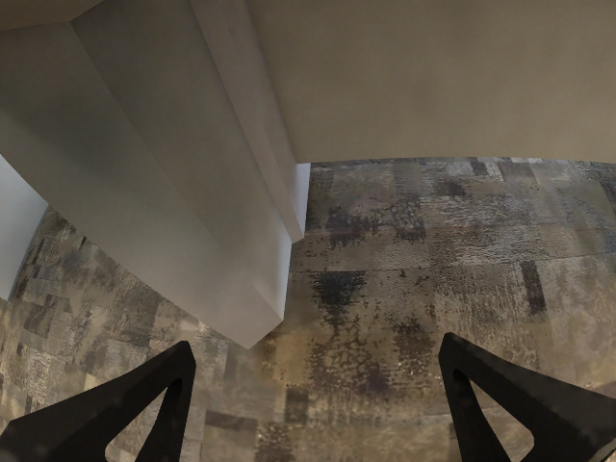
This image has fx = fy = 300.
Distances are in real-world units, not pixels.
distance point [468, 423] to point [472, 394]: 0.011 m
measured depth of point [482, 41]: 0.571 m
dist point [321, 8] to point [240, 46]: 0.222 m
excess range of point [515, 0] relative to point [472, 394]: 0.363 m
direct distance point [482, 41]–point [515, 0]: 0.152 m
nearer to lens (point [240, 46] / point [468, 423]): Point [468, 423]
